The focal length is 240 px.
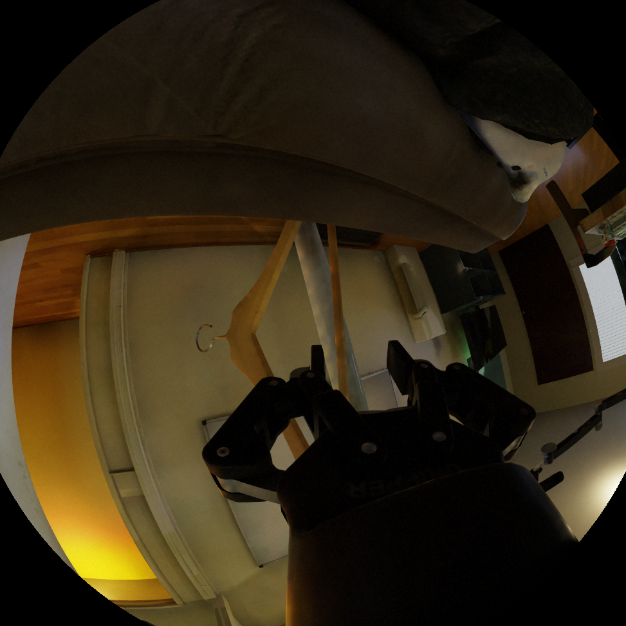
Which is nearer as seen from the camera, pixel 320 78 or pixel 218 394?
pixel 320 78

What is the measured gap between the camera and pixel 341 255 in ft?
5.687

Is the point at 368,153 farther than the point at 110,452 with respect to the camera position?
No

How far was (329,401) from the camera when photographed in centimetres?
9.1

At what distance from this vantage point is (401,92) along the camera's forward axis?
0.088m

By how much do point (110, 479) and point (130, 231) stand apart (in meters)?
1.199

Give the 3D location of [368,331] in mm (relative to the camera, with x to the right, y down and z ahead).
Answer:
(378, 123, 1615)

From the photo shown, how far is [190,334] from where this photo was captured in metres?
1.084

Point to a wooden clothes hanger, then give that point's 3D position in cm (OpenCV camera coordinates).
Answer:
(246, 319), at (-7.9, 0.8, 27.8)

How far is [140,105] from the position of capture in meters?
0.056

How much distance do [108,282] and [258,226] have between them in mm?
886

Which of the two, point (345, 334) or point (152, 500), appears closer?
point (345, 334)

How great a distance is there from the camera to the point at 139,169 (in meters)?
0.091

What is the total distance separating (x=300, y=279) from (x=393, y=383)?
943 mm

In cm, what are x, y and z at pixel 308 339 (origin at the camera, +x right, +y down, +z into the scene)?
(-2.6, 15.2, 138.4)

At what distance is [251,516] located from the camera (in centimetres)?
88.2

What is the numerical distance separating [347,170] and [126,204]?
0.482 ft

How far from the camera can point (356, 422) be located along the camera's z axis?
0.078m
